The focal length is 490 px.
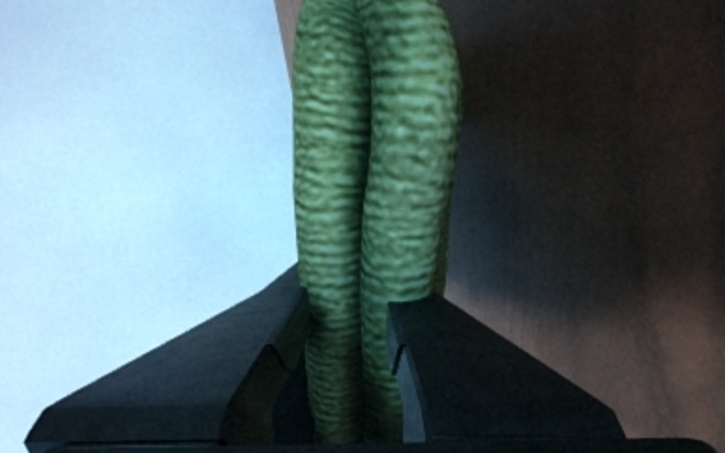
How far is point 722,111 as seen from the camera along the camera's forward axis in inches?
3.88

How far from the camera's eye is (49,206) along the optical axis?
1.157ft

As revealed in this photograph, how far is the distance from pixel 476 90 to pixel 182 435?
0.151 meters

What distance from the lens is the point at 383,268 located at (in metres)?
0.081

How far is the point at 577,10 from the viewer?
0.122m

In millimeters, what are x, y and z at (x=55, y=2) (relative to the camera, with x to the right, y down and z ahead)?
(-189, -138, 305)

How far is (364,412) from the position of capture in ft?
0.344

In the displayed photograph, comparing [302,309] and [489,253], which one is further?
[489,253]

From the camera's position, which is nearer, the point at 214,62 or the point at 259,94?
the point at 214,62

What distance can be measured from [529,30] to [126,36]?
288mm

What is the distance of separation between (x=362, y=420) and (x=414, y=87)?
7.1 cm

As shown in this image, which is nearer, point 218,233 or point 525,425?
point 525,425

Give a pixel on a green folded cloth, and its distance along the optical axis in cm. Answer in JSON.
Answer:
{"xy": [373, 87], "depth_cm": 7.6}

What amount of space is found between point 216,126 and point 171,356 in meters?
0.339

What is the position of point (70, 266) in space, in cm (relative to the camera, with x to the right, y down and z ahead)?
(-22.2, 3.1, 37.6)

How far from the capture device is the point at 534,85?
5.69 inches

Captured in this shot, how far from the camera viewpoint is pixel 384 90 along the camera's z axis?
7.4 centimetres

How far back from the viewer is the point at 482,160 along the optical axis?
0.594 ft
